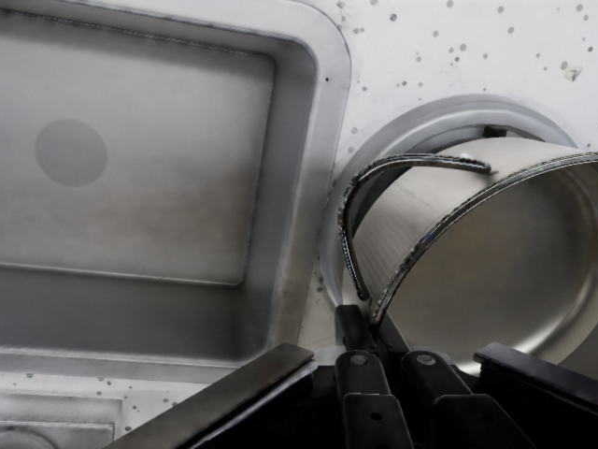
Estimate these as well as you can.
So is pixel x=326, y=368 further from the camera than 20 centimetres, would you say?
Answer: No.
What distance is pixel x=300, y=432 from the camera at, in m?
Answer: Depth: 0.115 metres.
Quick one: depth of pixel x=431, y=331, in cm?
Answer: Estimated at 22.5 centimetres.
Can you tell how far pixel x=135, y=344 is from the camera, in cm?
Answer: It's roughly 24.7 centimetres from the lens.
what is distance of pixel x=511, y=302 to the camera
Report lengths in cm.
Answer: Looks like 22.6 centimetres.
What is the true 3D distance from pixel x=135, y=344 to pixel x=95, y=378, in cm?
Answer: My estimate is 2.5 centimetres.
